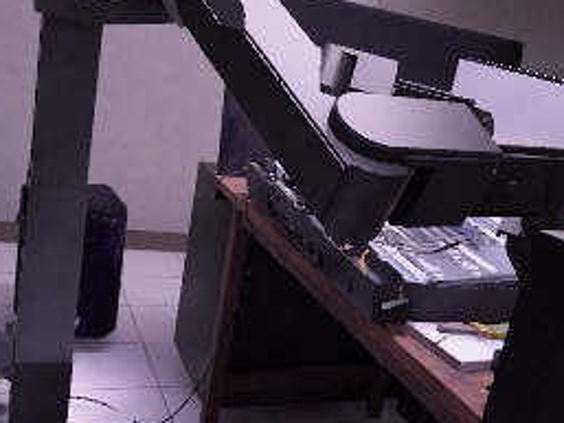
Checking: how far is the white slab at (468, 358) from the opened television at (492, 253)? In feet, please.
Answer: 1.2
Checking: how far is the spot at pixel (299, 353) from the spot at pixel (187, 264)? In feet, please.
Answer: 1.6
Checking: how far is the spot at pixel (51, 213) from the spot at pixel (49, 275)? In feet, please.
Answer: 0.3
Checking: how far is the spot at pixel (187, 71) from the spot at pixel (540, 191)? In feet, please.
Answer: 8.5
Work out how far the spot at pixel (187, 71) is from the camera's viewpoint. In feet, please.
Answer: 10.5
